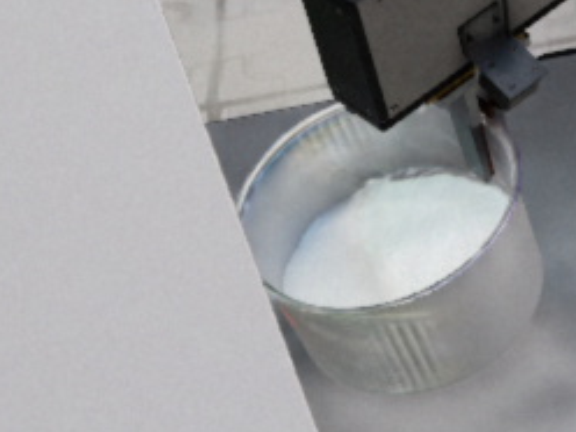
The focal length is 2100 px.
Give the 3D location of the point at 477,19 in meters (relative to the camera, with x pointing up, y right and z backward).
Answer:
(0.100, 0.096, -1.064)

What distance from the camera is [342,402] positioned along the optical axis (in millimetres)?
1177

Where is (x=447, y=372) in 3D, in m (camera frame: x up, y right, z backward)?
(-0.084, 0.085, -1.125)

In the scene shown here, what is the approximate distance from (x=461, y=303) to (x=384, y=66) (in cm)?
13.6

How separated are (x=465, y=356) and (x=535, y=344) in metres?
0.067

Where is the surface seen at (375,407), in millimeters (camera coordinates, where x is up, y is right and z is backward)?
(-106, 48, -1169)

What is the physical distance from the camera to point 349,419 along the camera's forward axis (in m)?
1.168

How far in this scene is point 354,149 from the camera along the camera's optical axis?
1192mm

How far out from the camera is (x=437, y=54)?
3.482 feet

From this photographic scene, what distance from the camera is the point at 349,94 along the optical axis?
1.070 metres

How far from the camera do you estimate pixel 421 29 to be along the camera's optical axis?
3.428ft

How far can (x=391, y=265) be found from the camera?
1163 millimetres

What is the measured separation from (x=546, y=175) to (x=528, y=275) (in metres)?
0.144

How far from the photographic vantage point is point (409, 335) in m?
1.096

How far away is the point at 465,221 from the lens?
3.835 feet

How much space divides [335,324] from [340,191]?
0.132 m

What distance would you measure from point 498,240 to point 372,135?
12.9 cm

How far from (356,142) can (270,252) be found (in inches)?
3.19
